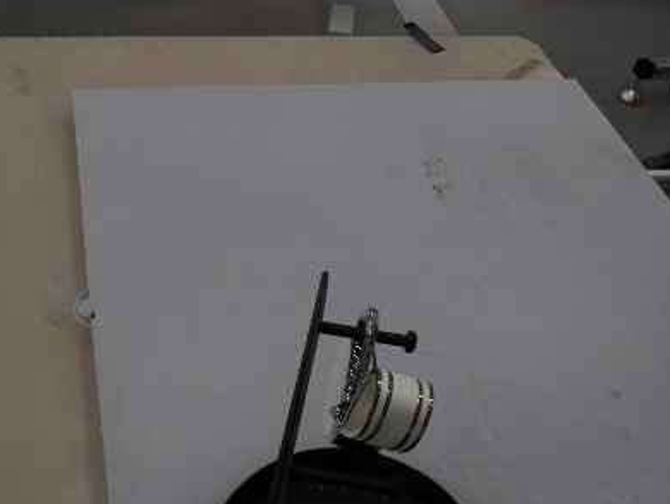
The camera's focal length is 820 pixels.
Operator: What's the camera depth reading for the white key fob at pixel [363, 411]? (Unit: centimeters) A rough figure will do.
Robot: Along the camera's viewing axis, the white key fob at pixel [363, 411] is 28 cm out.
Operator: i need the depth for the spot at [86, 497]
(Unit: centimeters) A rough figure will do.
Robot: Measured from the camera, the spot at [86, 497] is 48 cm away.
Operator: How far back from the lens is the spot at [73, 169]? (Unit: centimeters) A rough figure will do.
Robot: The spot at [73, 169] appears at a camera distance of 68 cm.
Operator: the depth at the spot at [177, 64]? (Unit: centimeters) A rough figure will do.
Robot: From the look of it, the spot at [177, 64] is 81 cm from the camera.
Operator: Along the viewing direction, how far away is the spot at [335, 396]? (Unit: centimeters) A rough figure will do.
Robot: The z-distance from the camera to the spot at [335, 396] is 36 cm.
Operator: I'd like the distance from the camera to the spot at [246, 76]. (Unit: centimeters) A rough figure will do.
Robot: The camera is separated from the spot at [246, 76] by 81 cm.
